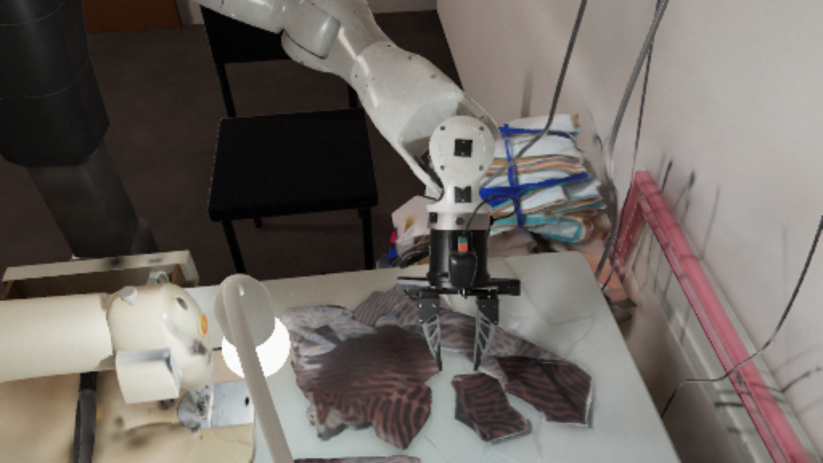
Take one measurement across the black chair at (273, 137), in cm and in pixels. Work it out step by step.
Actual size ≈ 41.8 cm
Edge pixels: (217, 140), (369, 134)
Size in the image = sqrt((369 - 217)^2 + (140 - 134)^2) = 152 px
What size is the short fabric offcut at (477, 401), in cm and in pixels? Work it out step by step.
Actual size ≈ 10.1 cm
Edge pixels: (459, 374), (502, 437)
Size in the image = sqrt((502 - 459)^2 + (437 - 374)^2) = 76 px
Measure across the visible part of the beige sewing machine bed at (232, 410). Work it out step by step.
Actual size ≈ 5.9 cm
Edge pixels: (232, 382), (232, 426)
Size in the image = 426 - 382 = 44 px
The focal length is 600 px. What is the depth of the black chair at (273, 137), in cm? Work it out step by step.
Distance = focal length * actual size / size in the image = 600 * 41.8 / 152 = 165.0 cm
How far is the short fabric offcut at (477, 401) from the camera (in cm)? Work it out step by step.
Distance = focal length * actual size / size in the image = 600 * 10.1 / 76 = 79.7 cm
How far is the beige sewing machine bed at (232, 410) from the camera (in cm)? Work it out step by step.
Distance = focal length * actual size / size in the image = 600 * 5.9 / 44 = 80.5 cm
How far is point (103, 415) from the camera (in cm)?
76.5
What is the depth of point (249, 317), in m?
0.411
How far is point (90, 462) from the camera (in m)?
0.716
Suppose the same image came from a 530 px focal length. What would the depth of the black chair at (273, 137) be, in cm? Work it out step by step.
Distance = focal length * actual size / size in the image = 530 * 41.8 / 152 = 145.8 cm
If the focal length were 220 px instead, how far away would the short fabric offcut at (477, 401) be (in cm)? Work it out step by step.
Distance = focal length * actual size / size in the image = 220 * 10.1 / 76 = 29.2 cm
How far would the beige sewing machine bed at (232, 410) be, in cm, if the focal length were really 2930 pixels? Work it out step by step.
Distance = focal length * actual size / size in the image = 2930 * 5.9 / 44 = 392.9 cm
